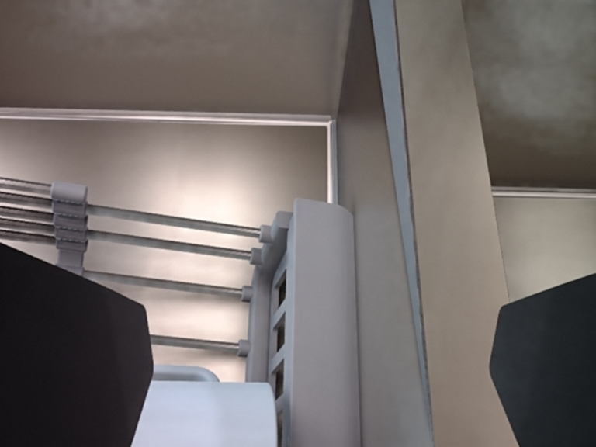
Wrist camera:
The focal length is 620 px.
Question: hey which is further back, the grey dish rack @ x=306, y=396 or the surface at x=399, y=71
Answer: The grey dish rack @ x=306, y=396.

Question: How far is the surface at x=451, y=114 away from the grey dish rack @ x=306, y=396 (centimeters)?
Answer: 14.7 centimetres.

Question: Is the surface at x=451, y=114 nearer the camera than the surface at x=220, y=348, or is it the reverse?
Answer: The surface at x=451, y=114.

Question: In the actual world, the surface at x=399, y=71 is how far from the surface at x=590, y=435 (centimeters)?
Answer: 16.7 centimetres.

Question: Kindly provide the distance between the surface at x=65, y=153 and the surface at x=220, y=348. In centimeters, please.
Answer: 18.6 centimetres.

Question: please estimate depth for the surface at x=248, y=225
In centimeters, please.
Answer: 40.7 centimetres.

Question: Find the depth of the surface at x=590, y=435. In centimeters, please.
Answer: 6.0 centimetres.

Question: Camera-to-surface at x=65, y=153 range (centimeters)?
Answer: 43.2 centimetres.

